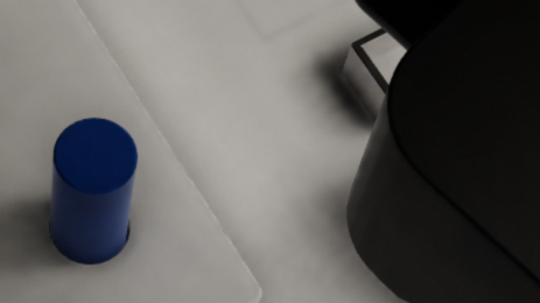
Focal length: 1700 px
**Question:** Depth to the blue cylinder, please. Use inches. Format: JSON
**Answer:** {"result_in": 12.7}

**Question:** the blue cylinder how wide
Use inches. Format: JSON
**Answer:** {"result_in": 0.6}

